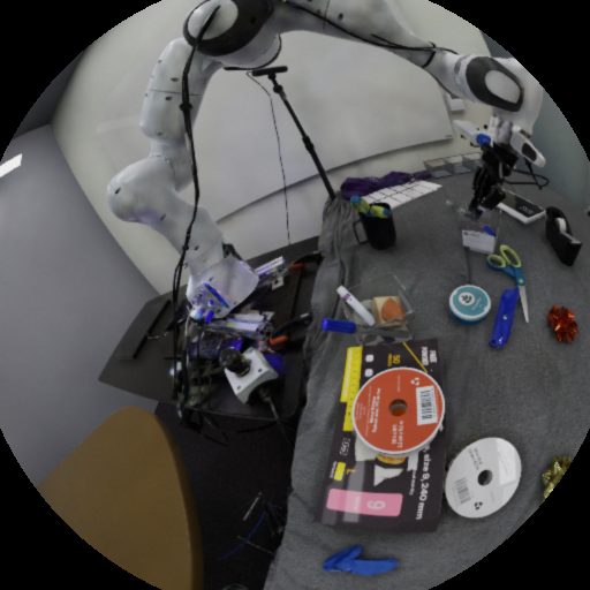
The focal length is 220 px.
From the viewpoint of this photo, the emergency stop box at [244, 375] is 0.357 m away.
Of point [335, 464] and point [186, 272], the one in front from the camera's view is point [335, 464].
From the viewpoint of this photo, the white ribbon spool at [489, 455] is 0.135 m away.
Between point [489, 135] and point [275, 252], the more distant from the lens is point [275, 252].
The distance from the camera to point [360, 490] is 0.161 m.
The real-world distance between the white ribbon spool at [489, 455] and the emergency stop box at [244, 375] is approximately 0.381 m.
